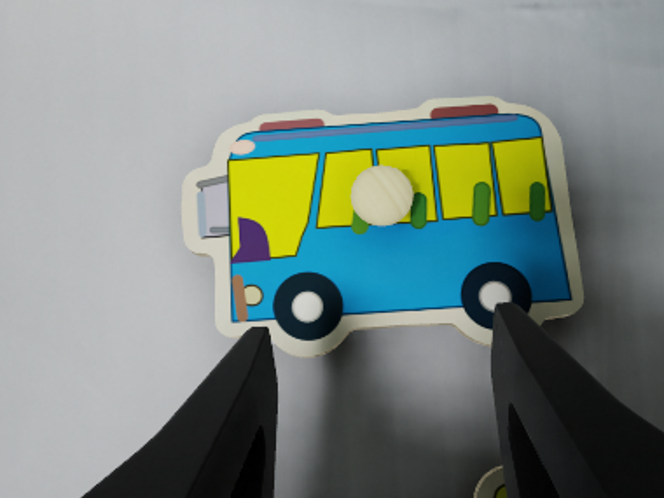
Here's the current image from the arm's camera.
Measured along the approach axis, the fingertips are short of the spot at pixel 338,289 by 3.3 cm.
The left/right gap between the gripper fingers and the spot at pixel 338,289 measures 0.8 cm to the left.
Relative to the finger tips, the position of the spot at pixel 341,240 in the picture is higher.
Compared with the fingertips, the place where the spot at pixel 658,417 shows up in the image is lower.
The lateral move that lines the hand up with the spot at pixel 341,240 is 0.7 cm to the left.
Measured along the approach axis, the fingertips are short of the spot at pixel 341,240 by 4.1 cm.
